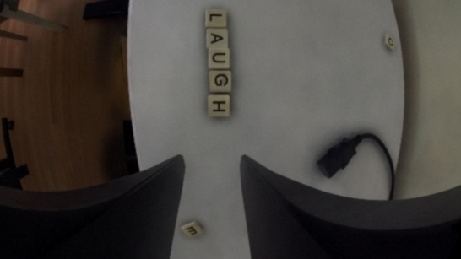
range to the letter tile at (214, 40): 0.16 m
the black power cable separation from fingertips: 0.14 m
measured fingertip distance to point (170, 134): 0.08 m
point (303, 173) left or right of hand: right
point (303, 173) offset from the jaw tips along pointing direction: 0.04 m
